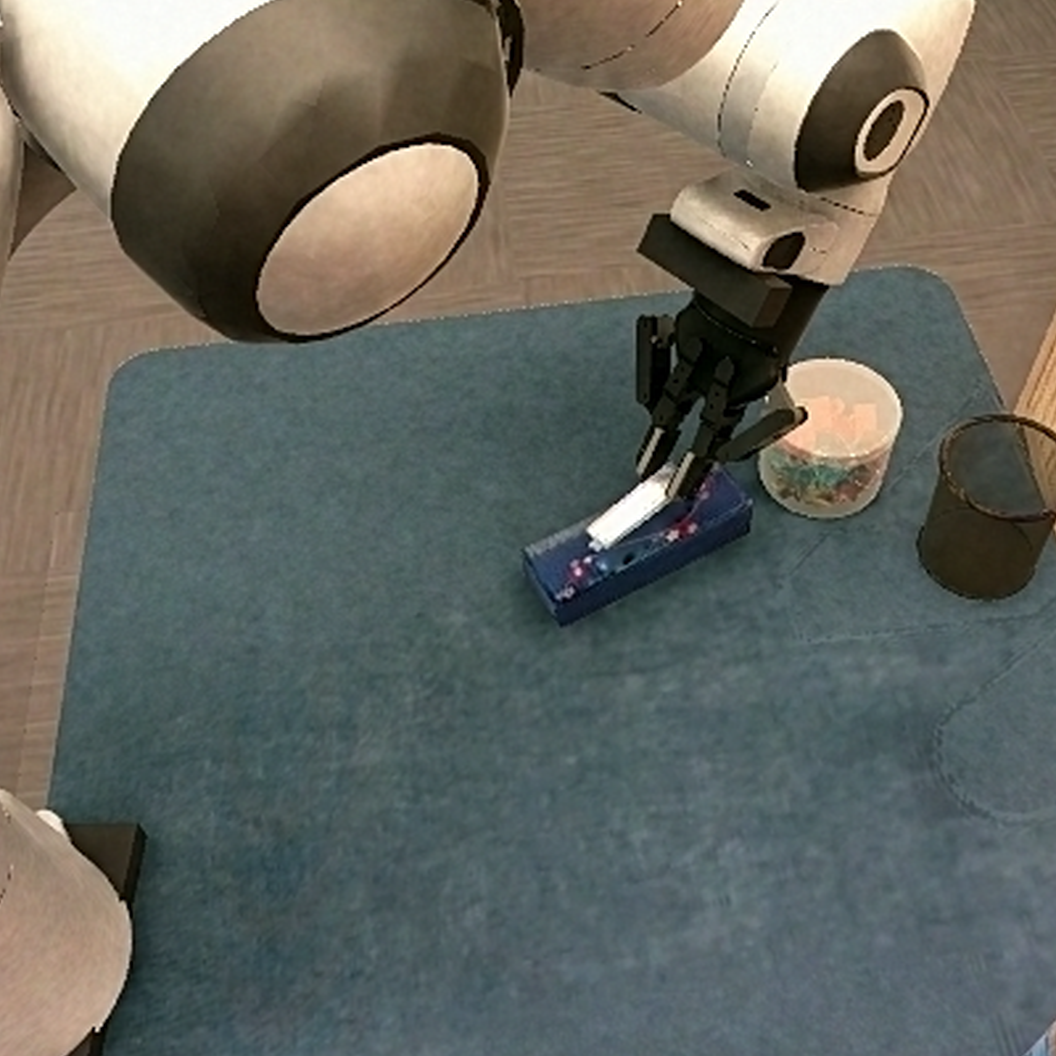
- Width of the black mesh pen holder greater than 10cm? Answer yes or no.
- No
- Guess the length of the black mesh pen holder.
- 13.0cm
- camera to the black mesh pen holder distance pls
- 82.1cm
